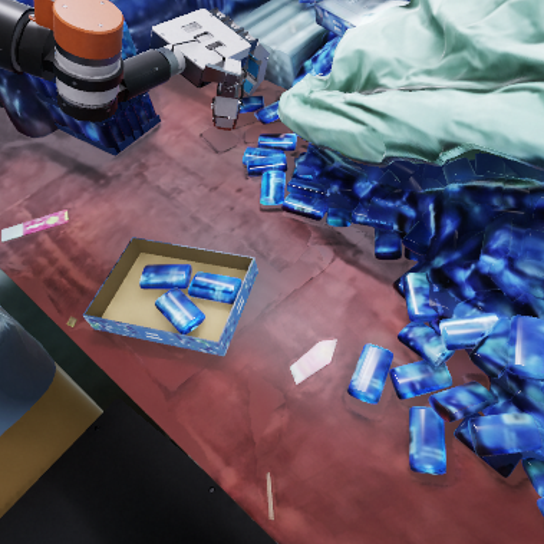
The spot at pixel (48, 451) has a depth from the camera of 98.3 cm.
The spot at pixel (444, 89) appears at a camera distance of 51.0 cm.
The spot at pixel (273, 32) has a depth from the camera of 86.6 cm.
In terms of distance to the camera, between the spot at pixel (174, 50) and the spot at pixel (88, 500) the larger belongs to the spot at pixel (88, 500).
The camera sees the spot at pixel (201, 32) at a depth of 73.2 cm.
